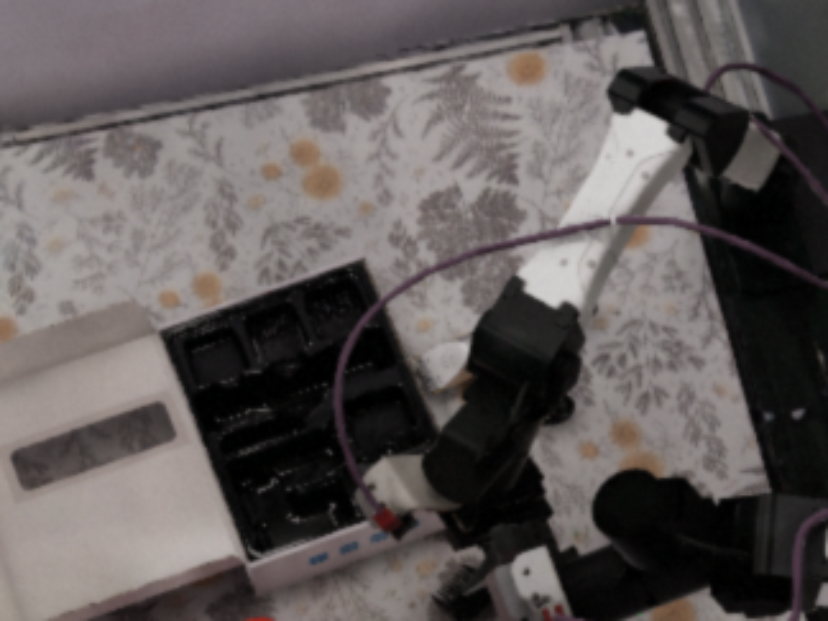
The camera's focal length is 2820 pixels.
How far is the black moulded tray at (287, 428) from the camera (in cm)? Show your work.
Real size ≈ 24.1 cm
Edge pixels: (262, 297), (346, 528)
Size in pixels = √((346 − 262)² + (528 − 297)²) = 246 px
Depth = focal length × real size ÷ size in pixels = 2820 × 24.1 ÷ 246 = 276.3 cm
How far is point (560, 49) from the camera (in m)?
2.829
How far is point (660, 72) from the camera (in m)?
2.347
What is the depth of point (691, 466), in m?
2.585
